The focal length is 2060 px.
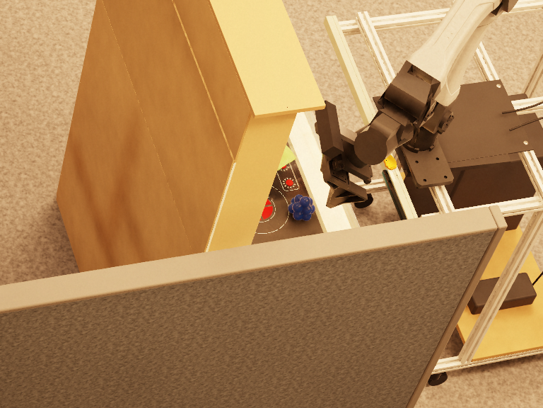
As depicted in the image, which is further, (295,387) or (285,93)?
(295,387)

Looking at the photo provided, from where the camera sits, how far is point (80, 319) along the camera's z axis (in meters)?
3.07

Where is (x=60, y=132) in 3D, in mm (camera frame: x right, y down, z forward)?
(-440, -150, 4291)

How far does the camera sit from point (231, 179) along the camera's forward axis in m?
3.19

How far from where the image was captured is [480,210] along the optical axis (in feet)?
10.72

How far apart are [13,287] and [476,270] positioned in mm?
792

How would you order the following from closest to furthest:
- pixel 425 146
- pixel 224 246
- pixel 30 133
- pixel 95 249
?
pixel 224 246 → pixel 425 146 → pixel 95 249 → pixel 30 133

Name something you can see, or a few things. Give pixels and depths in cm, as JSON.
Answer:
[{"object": "blue berry", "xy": [298, 210], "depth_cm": 345.5}]

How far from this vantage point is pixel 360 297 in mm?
3301

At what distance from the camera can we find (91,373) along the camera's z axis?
10.573 feet

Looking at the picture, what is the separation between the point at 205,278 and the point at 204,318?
0.405ft

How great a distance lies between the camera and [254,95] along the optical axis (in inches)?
120.05

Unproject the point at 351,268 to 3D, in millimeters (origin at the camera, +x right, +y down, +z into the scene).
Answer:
(125, 101, 3213)

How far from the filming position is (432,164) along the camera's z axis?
3583mm

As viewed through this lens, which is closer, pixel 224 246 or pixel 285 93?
pixel 285 93

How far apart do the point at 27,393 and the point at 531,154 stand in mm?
1034

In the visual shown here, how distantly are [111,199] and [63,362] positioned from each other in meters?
0.69

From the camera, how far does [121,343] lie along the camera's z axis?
317.5 cm
